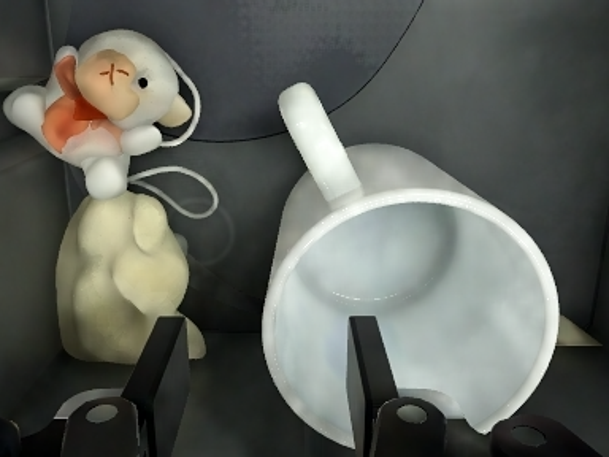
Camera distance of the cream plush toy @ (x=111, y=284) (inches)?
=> 8.4in
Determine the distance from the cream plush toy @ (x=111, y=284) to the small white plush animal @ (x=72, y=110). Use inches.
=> 2.5in
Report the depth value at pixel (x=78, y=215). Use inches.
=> 8.9in
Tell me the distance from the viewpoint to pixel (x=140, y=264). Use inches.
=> 8.1in
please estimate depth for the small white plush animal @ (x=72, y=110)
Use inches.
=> 8.0in
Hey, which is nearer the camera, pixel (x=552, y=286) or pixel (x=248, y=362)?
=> Pixel (x=552, y=286)
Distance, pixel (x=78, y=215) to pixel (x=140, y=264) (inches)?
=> 1.6in
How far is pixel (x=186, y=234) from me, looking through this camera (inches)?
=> 9.4in
